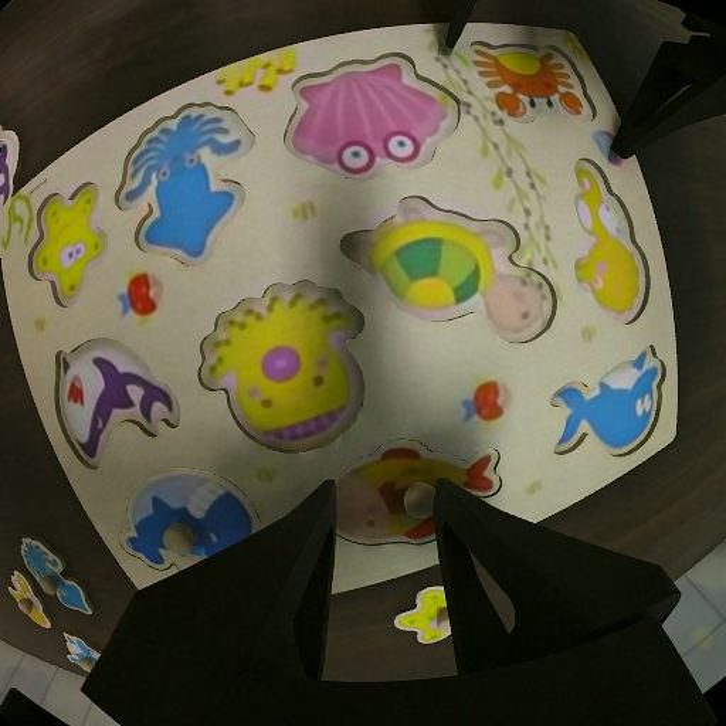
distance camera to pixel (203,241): 108 mm
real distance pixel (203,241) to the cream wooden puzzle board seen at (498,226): 106 mm
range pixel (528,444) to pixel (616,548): 122 mm
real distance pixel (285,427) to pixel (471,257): 90 mm
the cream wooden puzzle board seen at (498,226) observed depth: 114 mm
